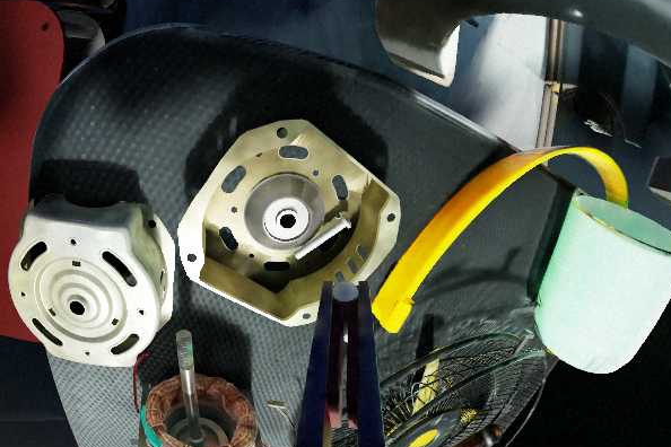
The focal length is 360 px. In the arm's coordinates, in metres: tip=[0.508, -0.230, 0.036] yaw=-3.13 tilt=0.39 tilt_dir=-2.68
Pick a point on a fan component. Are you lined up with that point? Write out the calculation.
Fan component: at (451, 424)
Where the gripper would land: (303, 223)
Error right in the image: about 0.124 m
Error up in the image: about -0.245 m
Image right, in the arm's axes = (cos(yaw), sin(yaw)) = (cos(-3.13), sin(-3.13)) = (-1.000, -0.012)
Image up, in the arm's axes = (-sin(yaw), cos(yaw)) = (0.012, -1.000)
Move = error right * image right + error up * image up = 0.124 * (-1.000, -0.012) + (-0.245) * (0.012, -1.000) = (-0.127, 0.244) m
Target = tip + move = (0.508, -0.230) + (-0.127, 0.244) = (0.381, 0.014) m
Length of the move = sqrt((-0.127)^2 + 0.244^2) = 0.275 m
Lined up (within 0.02 m)? 0.275 >= 0.02, so no
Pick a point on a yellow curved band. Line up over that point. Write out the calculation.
Yellow curved band: at (514, 165)
Where the gripper would land: (303, 223)
Error right in the image: about 0.134 m
Error up in the image: about 0.020 m
Image right, in the arm's axes = (cos(yaw), sin(yaw)) = (cos(-3.13), sin(-3.13)) = (-1.000, -0.012)
Image up, in the arm's axes = (-sin(yaw), cos(yaw)) = (0.012, -1.000)
Move = error right * image right + error up * image up = 0.134 * (-1.000, -0.012) + 0.020 * (0.012, -1.000) = (-0.134, -0.022) m
Target = tip + move = (0.508, -0.230) + (-0.134, -0.022) = (0.374, -0.252) m
Length of the move = sqrt((-0.134)^2 + (-0.022)^2) = 0.136 m
Already lined up (within 0.02 m)? 0.136 >= 0.02, so no
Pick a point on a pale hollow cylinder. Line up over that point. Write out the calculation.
Pale hollow cylinder: at (617, 260)
Where the gripper would land: (303, 223)
Error right in the image: about 0.193 m
Error up in the image: about -0.029 m
Image right, in the arm's axes = (cos(yaw), sin(yaw)) = (cos(-3.13), sin(-3.13)) = (-1.000, -0.012)
Image up, in the arm's axes = (-sin(yaw), cos(yaw)) = (0.012, -1.000)
Move = error right * image right + error up * image up = 0.193 * (-1.000, -0.012) + (-0.029) * (0.012, -1.000) = (-0.193, 0.027) m
Target = tip + move = (0.508, -0.230) + (-0.193, 0.027) = (0.315, -0.203) m
Length of the move = sqrt((-0.193)^2 + 0.027^2) = 0.195 m
Already lined up (within 0.02 m)? 0.195 >= 0.02, so no
